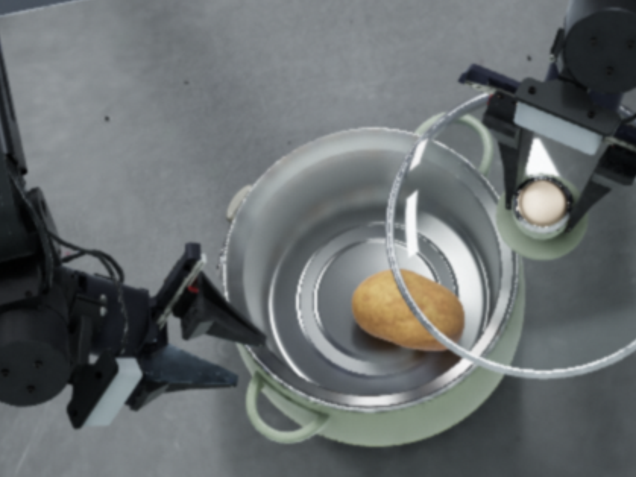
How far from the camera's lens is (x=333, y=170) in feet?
5.01

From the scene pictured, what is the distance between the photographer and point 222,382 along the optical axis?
4.594ft

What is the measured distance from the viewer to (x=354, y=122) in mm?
1649

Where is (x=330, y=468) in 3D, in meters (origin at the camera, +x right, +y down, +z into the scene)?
(0.010, 0.195, 1.551)

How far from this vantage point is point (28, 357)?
4.098ft

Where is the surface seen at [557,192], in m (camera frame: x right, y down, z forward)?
(0.177, -0.034, 1.348)

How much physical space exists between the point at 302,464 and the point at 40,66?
0.45 meters

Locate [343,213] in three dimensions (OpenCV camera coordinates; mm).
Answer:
(22, -22, 1575)

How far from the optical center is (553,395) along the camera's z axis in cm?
155.3

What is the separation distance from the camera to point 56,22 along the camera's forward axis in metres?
1.71

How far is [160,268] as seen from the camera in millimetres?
1622

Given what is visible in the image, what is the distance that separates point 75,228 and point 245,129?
0.18 m

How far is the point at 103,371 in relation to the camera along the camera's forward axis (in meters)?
1.26

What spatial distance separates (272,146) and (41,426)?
0.32 metres

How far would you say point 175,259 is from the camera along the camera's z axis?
5.326ft
